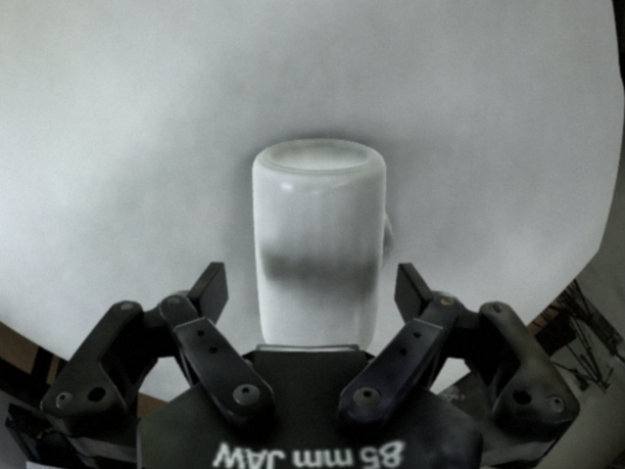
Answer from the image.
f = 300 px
[request] how much further is the white cup near (335, 291) than the surface at (150, 444) from the cam
Answer in centimetres. Leave out the unit.
[reply] 10.3
[request] Give me the depth of the surface at (58, 316). Answer in centimetres. Leave out the unit.
[reply] 19.2
[request] Does the surface at (392, 397) lie farther from the camera than the surface at (289, 335)? True or false?
[reply] False.
[request] the depth at the surface at (114, 273), in centimetres? Leave out the unit.
[reply] 18.9
[request] Give the depth of the surface at (522, 67) relative to the camera. Answer in centimetres. Leave out the unit.
[reply] 18.6
[request] Give me the depth of the surface at (372, 180). Answer in centimetres. Leave out the unit.
[reply] 13.1
[request] Can you measure the surface at (372, 180) to the white cup near (335, 291), in centimetres? Leave out the unit.
[reply] 5.8
